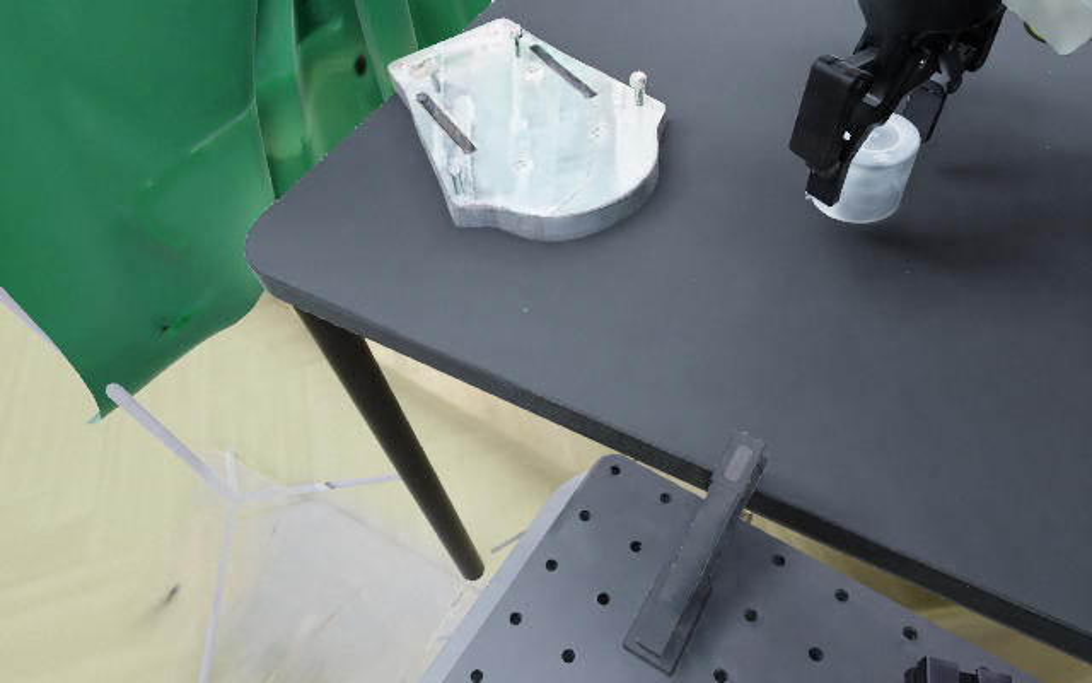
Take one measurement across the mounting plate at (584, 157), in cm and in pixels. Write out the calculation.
Real span ≈ 17.6 cm
Edge pixels: (435, 173), (646, 79)
Span in the image = sqrt((646 - 435)^2 + (173 - 79)^2) = 231 px
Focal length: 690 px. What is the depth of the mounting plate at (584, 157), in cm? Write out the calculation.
Depth = focal length * real span / span in the image = 690 * 17.6 / 231 = 52.6 cm
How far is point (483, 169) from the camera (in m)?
0.522
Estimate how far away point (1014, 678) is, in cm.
28.8
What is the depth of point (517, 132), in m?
0.545
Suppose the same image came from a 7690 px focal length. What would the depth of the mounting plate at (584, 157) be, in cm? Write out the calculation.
Depth = focal length * real span / span in the image = 7690 * 17.6 / 231 = 585.9 cm
